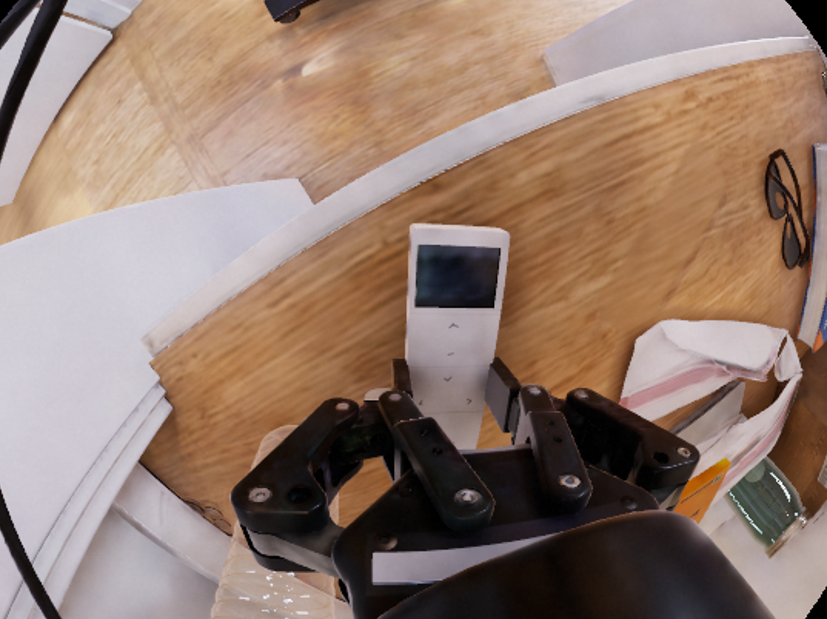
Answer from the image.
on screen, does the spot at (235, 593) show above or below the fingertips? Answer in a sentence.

The spot at (235, 593) appears below the fingertips in the image.

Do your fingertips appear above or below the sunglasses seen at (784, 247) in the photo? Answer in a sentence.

The fingertips appear below the sunglasses seen at (784, 247) in the photo.

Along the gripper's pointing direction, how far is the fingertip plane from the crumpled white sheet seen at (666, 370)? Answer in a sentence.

The forward offset of the crumpled white sheet seen at (666, 370) from the gripper's fingertips along the gripper's axis is 0.9 in.

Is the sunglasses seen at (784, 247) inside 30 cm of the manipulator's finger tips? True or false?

false

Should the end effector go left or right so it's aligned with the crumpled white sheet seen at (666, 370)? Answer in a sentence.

Relative to the gripper, the crumpled white sheet seen at (666, 370) is on the right.

